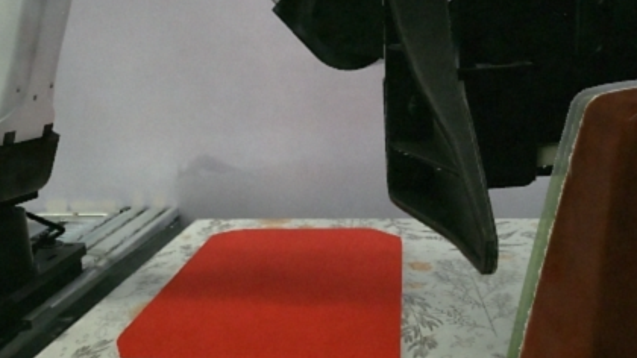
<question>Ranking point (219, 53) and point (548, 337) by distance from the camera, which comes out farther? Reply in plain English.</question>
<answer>Comparing point (548, 337) and point (219, 53), the more distant object is point (219, 53).</answer>
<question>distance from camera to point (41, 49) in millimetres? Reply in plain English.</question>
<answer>In this image, the depth of point (41, 49) is roughly 463 mm.</answer>
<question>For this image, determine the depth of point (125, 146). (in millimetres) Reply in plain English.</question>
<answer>In this image, the depth of point (125, 146) is roughly 838 mm.</answer>
